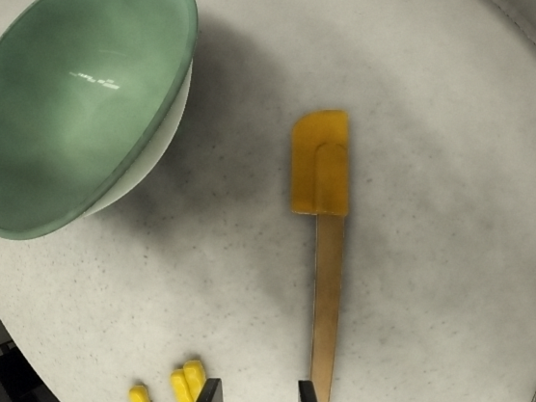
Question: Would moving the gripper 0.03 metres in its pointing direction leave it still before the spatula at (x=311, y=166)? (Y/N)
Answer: Y

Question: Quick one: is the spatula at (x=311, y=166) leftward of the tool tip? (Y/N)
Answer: N

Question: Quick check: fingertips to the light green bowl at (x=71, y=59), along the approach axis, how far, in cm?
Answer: 2.3

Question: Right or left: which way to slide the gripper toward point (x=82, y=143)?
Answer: left

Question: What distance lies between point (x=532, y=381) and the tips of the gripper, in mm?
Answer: 270

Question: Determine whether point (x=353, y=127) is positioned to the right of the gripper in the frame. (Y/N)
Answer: Y

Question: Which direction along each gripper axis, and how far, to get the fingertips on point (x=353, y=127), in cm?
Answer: 5.9 to the right; 15.1 up; 6.1 forward

